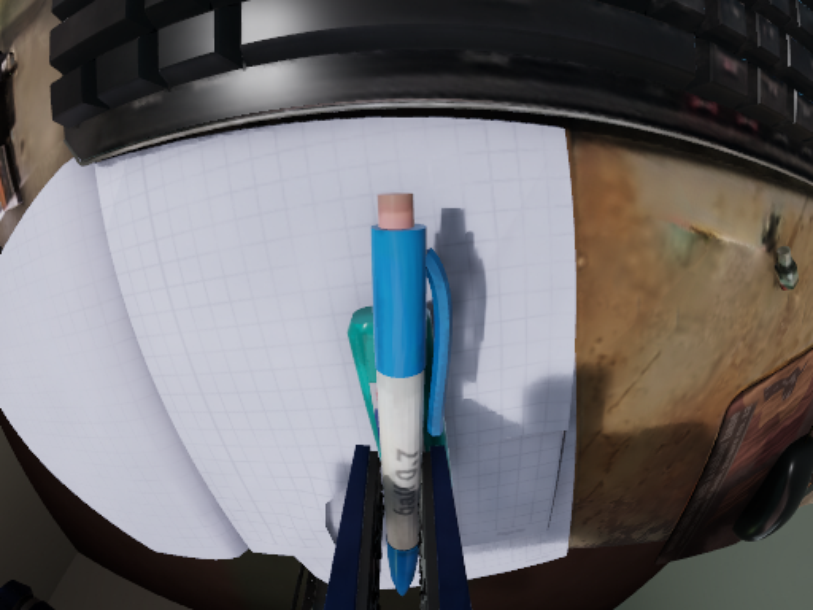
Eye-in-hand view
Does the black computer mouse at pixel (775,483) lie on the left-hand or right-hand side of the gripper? Right
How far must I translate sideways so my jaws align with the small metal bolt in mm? 166 mm to the right
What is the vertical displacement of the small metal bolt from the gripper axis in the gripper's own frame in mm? 53 mm up
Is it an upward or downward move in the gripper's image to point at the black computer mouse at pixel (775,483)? Down
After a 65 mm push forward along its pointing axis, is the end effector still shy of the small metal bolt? No
